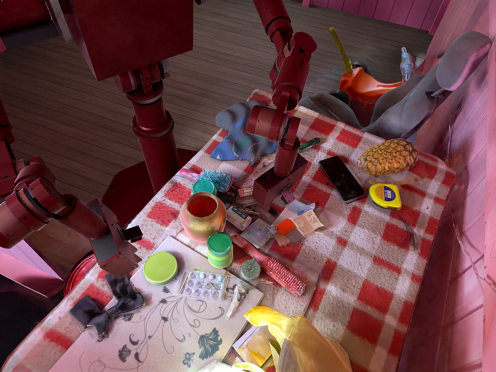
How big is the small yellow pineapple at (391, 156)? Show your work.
True size ~ 18.6 cm
Endpoints: (356, 166), (417, 149)
Size in the image = sqrt((417 - 356)**2 + (166 - 149)**2) = 63 px
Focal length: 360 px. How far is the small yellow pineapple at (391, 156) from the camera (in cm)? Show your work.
Distance = focal length * true size / size in the image = 360 * 18.6 / 63 = 106.3 cm
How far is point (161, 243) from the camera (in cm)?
95.7
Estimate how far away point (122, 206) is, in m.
1.638
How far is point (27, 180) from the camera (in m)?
0.607
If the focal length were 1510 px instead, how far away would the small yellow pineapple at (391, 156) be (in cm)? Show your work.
Distance = focal length * true size / size in the image = 1510 * 18.6 / 63 = 445.8 cm
